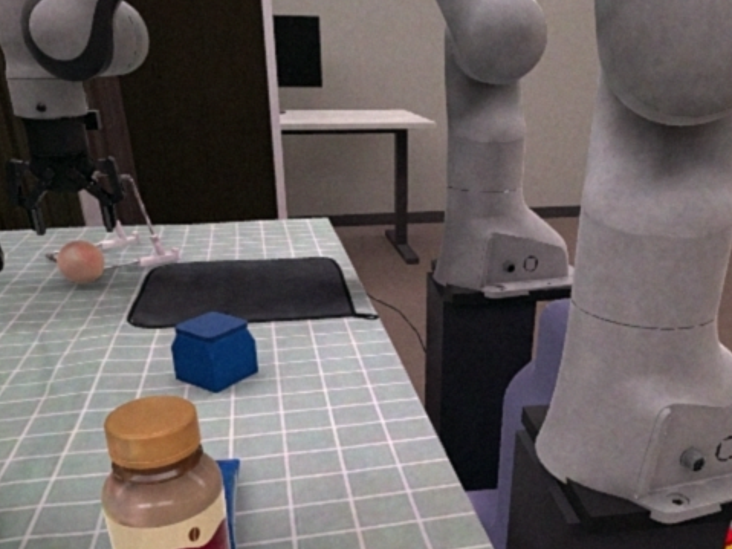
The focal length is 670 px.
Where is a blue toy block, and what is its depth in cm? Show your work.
Position in the image: (196, 344)
Edges: (174, 367), (252, 336)
Size in pixels = √((252 - 174)² + (367 - 336)²) = 84 px
True size ≈ 8.8 cm
Distance = focal length · true size / size in pixels = 670 · 8.8 / 84 = 70.2 cm
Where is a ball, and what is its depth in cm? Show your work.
Position in the image: (87, 268)
Edges: (80, 240), (80, 282)
Size in pixels = 282 - 240 = 42 px
True size ≈ 6.1 cm
Distance = focal length · true size / size in pixels = 670 · 6.1 / 42 = 97.3 cm
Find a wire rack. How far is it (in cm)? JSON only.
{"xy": [142, 260], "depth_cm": 107.5}
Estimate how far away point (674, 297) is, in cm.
46.6
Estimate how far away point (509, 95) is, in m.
0.934
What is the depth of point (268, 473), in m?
0.566
